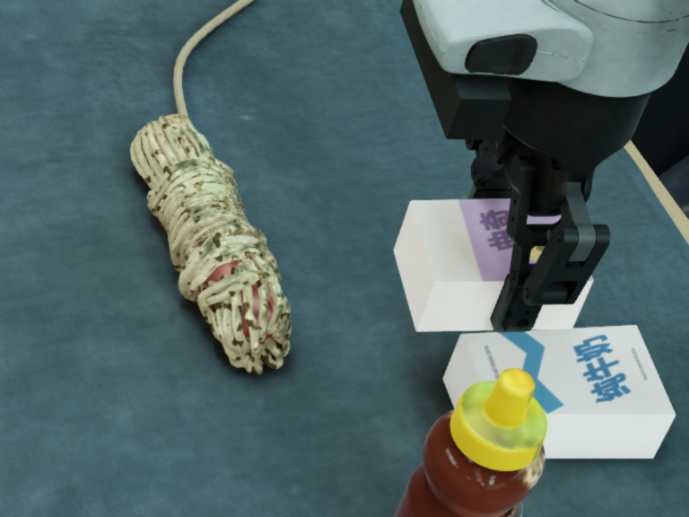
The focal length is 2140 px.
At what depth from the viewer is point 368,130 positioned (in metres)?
1.317

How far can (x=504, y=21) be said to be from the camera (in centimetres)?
95.7

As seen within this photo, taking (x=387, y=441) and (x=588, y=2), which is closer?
(x=588, y=2)

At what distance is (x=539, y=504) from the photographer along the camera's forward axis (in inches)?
44.77

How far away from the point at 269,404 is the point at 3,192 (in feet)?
0.661

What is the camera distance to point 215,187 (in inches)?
46.79

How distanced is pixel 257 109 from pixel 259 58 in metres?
0.048

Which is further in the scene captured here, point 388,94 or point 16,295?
point 388,94

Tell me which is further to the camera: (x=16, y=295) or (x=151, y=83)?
(x=151, y=83)

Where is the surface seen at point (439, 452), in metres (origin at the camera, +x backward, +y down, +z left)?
(-0.989, 0.090, -0.044)

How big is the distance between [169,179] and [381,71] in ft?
0.720

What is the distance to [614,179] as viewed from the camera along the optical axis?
1.338m

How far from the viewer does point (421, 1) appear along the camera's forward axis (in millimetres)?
977

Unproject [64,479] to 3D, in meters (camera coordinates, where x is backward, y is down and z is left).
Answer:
(-1.076, 0.111, 0.141)

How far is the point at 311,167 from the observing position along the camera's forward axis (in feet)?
4.203

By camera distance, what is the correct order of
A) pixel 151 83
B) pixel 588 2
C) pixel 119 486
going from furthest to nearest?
1. pixel 151 83
2. pixel 119 486
3. pixel 588 2

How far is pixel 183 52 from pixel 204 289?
21.7 centimetres

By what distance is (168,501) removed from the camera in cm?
108.2

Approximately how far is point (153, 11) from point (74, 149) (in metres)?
0.144

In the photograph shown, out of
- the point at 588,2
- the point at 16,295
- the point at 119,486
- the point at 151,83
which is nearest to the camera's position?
the point at 588,2

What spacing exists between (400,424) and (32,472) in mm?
204

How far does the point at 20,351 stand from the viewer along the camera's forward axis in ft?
3.701

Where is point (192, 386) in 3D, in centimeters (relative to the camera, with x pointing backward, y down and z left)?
(-113.9, 6.8, 8.1)
